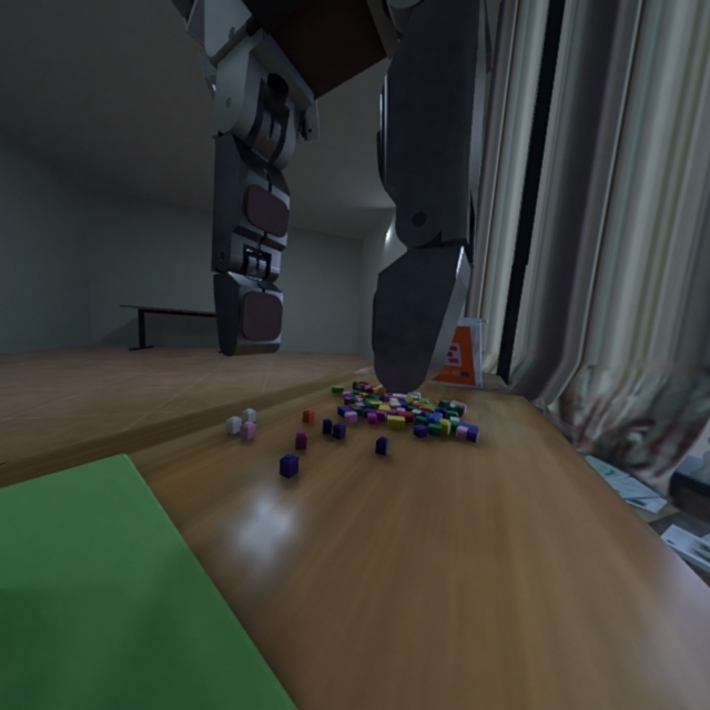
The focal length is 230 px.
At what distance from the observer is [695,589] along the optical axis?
8.7 centimetres

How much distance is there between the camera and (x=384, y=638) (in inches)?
2.65

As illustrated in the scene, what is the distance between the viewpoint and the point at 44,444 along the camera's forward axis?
3.184 feet

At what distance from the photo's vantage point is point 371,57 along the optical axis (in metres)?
0.117

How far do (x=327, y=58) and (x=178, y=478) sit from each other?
24.3 cm

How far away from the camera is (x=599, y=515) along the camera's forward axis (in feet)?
0.400

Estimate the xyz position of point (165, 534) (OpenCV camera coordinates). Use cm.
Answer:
(-7.6, 7.2, 9.1)

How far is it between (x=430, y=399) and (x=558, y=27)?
3.157 ft

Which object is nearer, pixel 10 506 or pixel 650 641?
pixel 650 641

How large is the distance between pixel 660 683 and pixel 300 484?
0.135 meters

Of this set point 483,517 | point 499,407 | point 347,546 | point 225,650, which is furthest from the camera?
point 499,407

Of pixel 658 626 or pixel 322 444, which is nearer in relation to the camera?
pixel 658 626

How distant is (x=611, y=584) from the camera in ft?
0.285

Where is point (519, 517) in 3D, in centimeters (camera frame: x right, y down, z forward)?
(8.5, 8.4, 11.7)

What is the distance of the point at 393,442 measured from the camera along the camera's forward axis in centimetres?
18.9

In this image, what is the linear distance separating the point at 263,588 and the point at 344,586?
1.10 inches

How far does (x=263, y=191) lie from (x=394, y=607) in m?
0.199

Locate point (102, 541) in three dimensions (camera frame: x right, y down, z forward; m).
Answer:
(-0.096, 0.071, 0.086)

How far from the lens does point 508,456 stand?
0.583ft

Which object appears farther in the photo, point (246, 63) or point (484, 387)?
point (484, 387)

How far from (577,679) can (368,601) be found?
58 mm

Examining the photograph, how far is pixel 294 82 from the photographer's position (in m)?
0.127

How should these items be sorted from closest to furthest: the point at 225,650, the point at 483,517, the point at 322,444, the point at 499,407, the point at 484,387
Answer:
the point at 225,650
the point at 483,517
the point at 322,444
the point at 499,407
the point at 484,387
